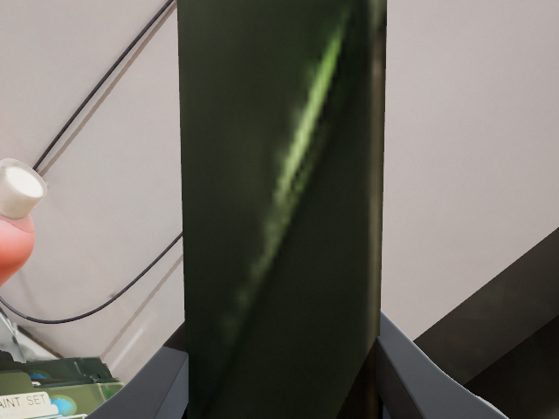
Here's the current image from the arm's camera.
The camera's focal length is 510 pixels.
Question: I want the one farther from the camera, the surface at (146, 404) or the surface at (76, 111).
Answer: the surface at (76, 111)

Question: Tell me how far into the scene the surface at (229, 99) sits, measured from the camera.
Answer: about 8.6 cm

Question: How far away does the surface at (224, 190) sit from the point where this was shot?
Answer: about 8.7 cm

